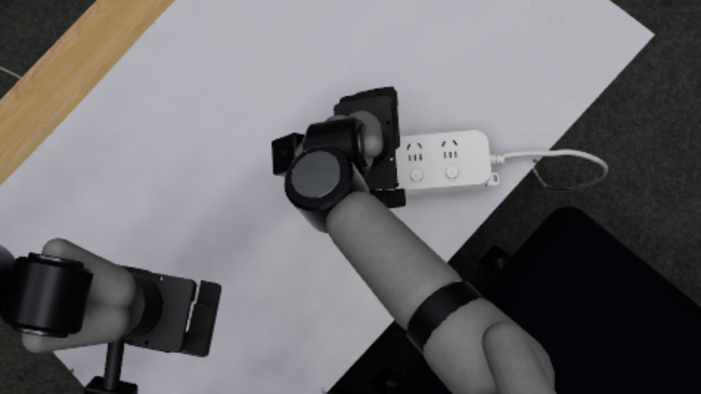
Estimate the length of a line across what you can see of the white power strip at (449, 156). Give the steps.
Physical span ≈ 7.1 cm
Edge pixels: (447, 132), (452, 191)
Apparent span = √((452 − 447)² + (191 − 132)²) = 59 px
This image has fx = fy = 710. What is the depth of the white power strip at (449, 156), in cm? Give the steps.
Distance = focal length × physical span ÷ apparent span = 710 × 7.1 ÷ 59 = 85.4 cm
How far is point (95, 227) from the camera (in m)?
0.92
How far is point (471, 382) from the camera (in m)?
0.49
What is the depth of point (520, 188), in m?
1.53
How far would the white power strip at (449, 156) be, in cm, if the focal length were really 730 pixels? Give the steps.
Distance = focal length × physical span ÷ apparent span = 730 × 7.1 ÷ 59 = 87.8 cm
